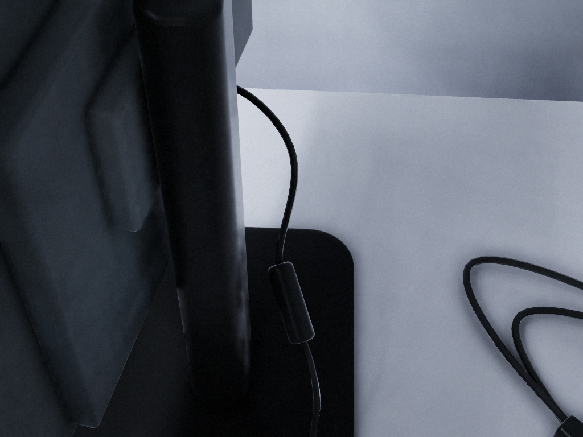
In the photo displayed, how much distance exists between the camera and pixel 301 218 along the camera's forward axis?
2.183 feet

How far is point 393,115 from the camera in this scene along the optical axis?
72.6 cm

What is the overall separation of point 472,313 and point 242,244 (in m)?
0.207

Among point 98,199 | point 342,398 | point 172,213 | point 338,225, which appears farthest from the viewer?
point 338,225

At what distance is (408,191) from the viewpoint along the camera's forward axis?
0.680 metres

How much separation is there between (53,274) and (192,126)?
2.99 inches

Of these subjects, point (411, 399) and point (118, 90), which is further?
point (411, 399)

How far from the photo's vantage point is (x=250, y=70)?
85.3cm

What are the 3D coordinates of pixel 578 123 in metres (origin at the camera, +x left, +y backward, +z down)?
(-0.212, -0.721, -0.070)

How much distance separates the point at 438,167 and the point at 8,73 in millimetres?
422

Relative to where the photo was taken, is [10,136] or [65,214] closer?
[10,136]

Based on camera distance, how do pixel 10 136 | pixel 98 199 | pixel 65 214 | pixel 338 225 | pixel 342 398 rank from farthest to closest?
pixel 338 225, pixel 342 398, pixel 98 199, pixel 65 214, pixel 10 136

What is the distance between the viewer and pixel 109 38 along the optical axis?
0.362 metres

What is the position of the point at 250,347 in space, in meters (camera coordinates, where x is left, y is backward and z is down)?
(0.024, -0.560, 0.074)

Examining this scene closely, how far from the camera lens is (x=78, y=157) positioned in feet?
1.170

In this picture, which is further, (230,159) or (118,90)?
(230,159)

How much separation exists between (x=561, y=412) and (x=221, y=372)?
199 mm

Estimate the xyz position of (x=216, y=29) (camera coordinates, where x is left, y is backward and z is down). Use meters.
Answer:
(0.026, -0.342, -0.066)

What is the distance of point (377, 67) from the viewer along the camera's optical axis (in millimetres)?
842

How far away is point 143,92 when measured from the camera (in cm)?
37.5

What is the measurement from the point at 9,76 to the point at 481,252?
0.399m

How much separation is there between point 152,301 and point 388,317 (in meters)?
0.147

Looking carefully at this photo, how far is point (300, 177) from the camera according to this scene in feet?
2.258
